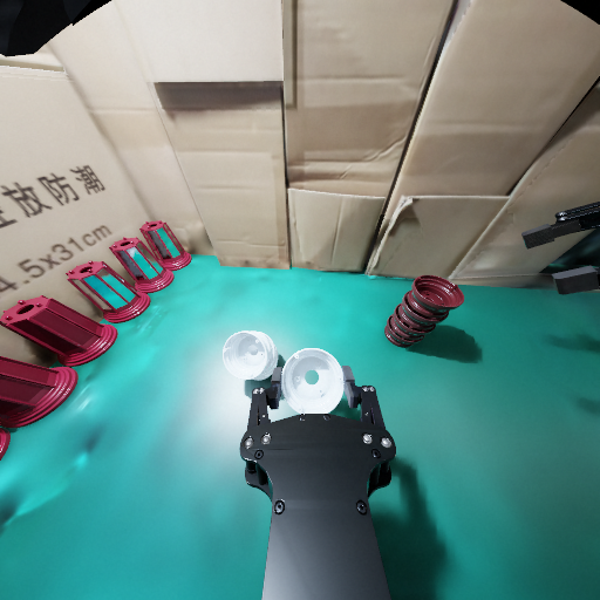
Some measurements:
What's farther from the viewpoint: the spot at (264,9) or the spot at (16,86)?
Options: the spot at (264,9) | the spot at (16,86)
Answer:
the spot at (16,86)
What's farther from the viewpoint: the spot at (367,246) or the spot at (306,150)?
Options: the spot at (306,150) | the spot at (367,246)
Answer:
the spot at (367,246)
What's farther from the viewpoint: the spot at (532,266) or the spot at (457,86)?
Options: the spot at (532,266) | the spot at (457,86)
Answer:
the spot at (532,266)
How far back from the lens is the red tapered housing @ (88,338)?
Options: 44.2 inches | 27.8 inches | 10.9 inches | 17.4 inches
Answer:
10.9 inches
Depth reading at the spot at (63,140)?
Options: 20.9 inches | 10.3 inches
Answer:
10.3 inches
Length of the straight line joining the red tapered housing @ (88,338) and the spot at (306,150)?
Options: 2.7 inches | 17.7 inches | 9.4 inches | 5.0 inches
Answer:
17.7 inches
